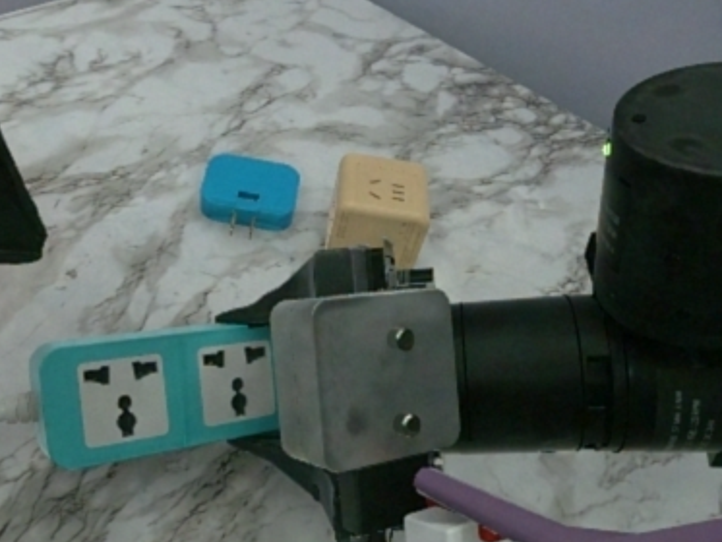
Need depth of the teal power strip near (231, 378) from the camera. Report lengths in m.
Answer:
approximately 0.288 m
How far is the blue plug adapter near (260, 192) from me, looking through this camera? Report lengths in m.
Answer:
approximately 0.459 m
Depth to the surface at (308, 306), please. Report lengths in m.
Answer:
approximately 0.157 m
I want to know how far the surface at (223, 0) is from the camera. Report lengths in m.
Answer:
approximately 0.676 m
